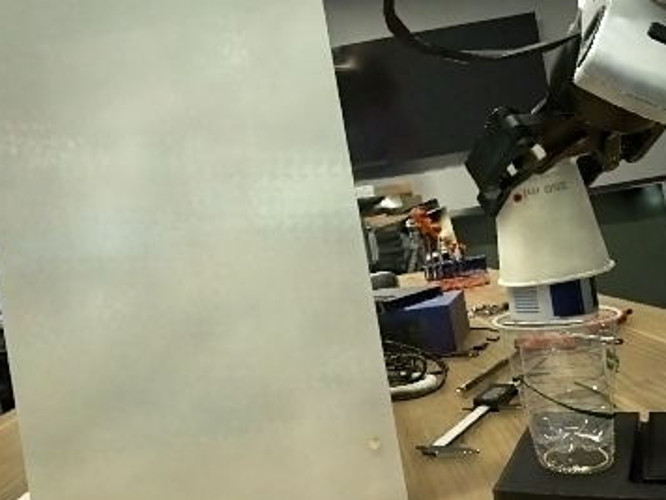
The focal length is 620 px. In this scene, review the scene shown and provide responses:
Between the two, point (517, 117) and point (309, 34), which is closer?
point (517, 117)

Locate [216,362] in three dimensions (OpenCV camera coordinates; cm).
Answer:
(-9.2, 8.8, 49.3)

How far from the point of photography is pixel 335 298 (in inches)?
19.25

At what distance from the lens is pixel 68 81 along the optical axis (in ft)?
1.605

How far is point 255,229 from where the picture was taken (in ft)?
1.605

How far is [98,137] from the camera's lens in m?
0.490

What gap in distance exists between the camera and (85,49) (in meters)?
0.488

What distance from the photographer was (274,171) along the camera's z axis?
487mm

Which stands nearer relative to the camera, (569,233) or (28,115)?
(569,233)

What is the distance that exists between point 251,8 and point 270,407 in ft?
1.038

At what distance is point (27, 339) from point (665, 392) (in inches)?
24.64

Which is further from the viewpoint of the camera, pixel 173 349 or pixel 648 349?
pixel 648 349

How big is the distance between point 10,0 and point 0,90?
7.2 cm

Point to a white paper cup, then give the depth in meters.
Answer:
[543, 246], 0.439 meters

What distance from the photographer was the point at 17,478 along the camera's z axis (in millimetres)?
774

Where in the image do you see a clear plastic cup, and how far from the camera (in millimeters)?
[580, 360], 435 millimeters

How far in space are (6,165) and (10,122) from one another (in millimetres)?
34

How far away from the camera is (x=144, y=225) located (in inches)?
19.34

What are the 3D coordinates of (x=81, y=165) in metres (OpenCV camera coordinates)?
(-0.200, -0.067, 0.491)

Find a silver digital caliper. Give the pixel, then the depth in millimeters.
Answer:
(494,403), 694 millimeters
